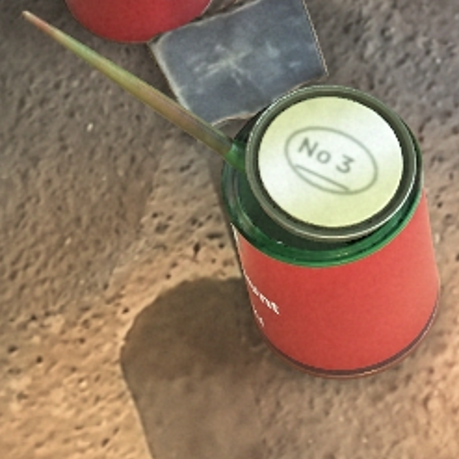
1. Does the lid at (365,160) measure wider than 0.17 feet across? Write 1 for yes and 0 for no.
1
2. Camera distance of the lid at (365,160)? Report lengths in feet. Digits only.
5.7
